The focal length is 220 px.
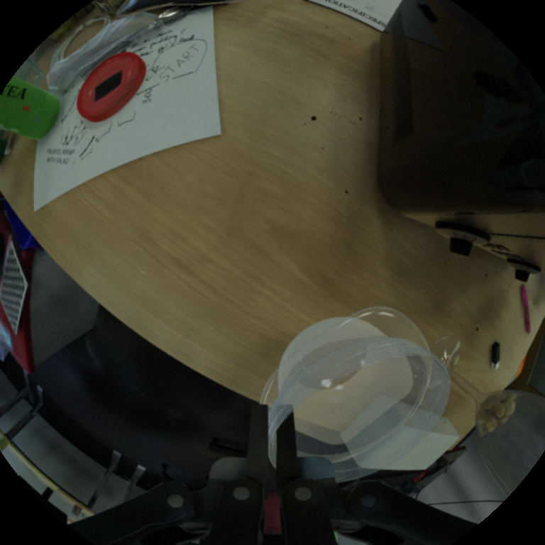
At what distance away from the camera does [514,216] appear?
2.39 inches

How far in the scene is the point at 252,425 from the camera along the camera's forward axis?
0.07 metres

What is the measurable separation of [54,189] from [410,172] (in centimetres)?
35.8

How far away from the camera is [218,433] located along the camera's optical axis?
44.96 inches

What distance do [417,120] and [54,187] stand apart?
0.36 metres

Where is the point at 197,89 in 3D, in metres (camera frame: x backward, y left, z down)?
(-0.154, 0.071, -0.173)

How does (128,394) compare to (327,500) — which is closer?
(327,500)

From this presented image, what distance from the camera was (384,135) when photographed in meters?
0.14

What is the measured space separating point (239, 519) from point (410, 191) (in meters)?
0.18

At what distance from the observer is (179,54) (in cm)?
14.3

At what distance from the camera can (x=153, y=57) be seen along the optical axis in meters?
0.14

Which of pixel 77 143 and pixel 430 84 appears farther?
pixel 77 143

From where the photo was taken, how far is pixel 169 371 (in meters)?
1.05

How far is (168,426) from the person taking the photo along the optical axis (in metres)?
1.14

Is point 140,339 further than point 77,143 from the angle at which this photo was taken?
Yes

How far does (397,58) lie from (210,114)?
174 mm

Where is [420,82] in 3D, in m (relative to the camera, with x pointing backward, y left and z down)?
(-0.085, -0.096, -0.123)
